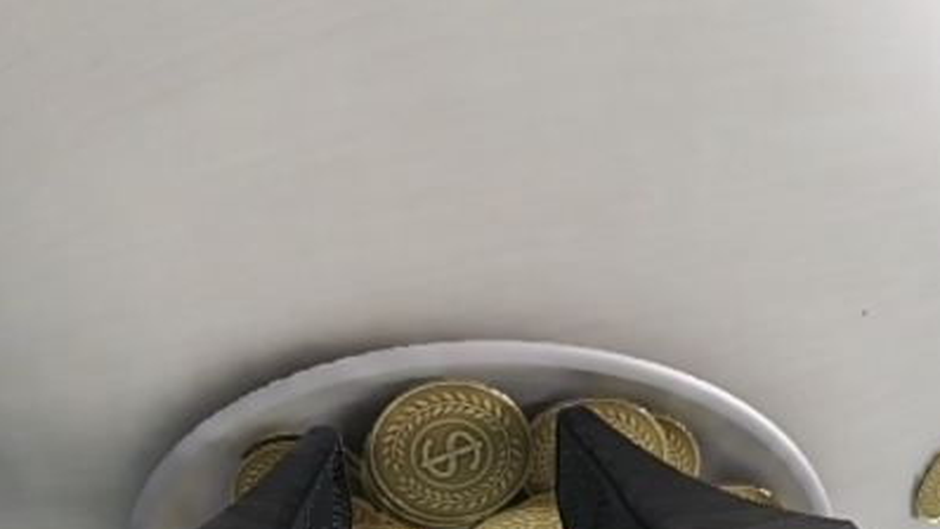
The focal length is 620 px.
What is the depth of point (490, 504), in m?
0.13
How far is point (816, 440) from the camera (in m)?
0.14
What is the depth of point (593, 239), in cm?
12.1
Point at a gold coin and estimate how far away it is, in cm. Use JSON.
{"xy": [440, 426], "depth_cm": 12.3}
